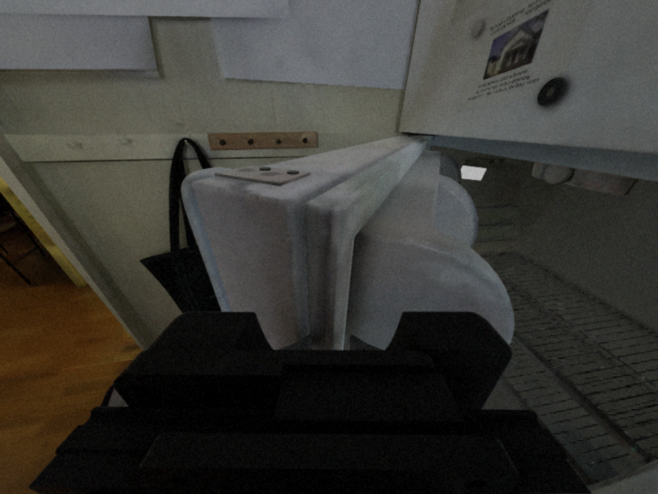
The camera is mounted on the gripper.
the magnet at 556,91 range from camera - 25.2 cm
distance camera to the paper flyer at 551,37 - 25.7 cm
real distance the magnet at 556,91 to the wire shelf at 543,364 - 57.0 cm
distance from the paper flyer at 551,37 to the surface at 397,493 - 46.0 cm
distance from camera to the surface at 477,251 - 88.0 cm
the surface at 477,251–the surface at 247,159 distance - 97.1 cm
